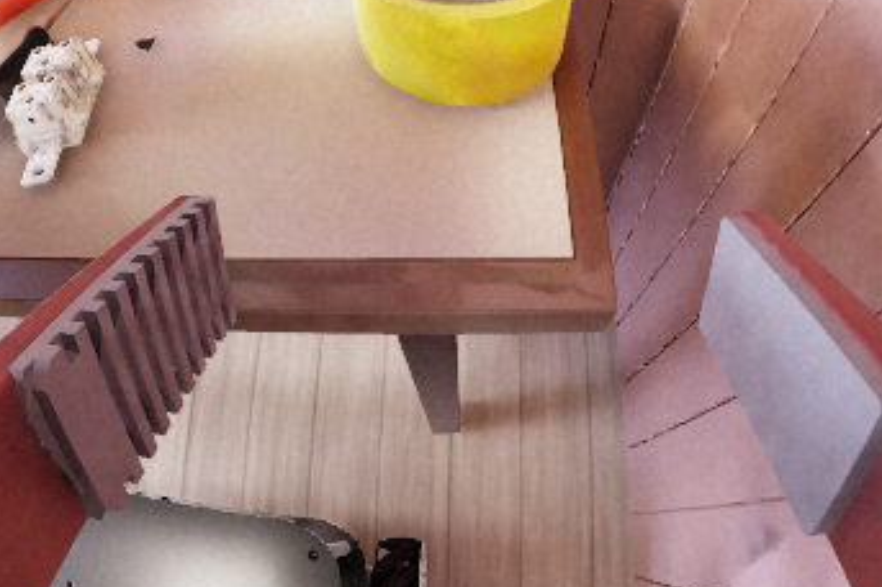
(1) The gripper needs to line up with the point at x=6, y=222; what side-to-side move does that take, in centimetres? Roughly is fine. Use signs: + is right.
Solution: -23
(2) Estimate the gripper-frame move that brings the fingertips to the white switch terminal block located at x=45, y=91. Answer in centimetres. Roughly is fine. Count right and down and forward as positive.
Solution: (-20, -1, +15)
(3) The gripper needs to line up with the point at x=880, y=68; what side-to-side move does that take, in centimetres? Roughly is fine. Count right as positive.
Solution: +28
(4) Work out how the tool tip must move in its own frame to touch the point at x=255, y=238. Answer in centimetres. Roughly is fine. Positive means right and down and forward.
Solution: (-8, +5, +12)
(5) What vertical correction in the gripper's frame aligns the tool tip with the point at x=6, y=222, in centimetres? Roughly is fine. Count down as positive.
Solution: +4
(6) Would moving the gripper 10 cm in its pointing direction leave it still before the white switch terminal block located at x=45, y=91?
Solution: yes
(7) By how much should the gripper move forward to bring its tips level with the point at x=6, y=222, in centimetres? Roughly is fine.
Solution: 12
